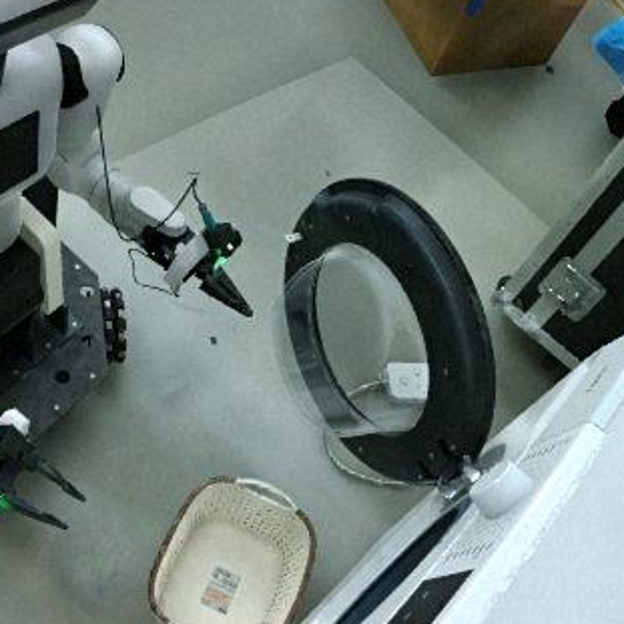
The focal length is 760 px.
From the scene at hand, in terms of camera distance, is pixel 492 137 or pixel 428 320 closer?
pixel 428 320

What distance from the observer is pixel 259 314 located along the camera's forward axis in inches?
66.66

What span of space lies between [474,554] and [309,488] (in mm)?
910

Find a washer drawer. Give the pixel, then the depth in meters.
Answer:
(602, 388), 0.736 meters

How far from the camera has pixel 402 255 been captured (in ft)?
3.266

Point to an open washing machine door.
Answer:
(386, 390)

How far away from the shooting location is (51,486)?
52.84 inches

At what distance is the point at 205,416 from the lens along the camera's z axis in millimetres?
1518

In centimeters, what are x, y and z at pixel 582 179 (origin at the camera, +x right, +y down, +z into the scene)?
(87.7, -42.6, 234.3)

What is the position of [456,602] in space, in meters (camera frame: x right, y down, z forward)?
(0.104, 0.224, 0.548)

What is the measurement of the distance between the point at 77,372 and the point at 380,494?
647mm

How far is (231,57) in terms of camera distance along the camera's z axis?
7.064ft

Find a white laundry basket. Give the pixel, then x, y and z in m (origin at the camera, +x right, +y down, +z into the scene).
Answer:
[199, 598], at (-0.211, 0.513, 1.304)

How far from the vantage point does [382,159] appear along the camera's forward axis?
6.882 ft

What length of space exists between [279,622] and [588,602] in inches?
29.41

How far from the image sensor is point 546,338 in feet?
5.503

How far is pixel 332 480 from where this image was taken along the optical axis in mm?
1519

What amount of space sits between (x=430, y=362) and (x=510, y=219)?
1234 millimetres
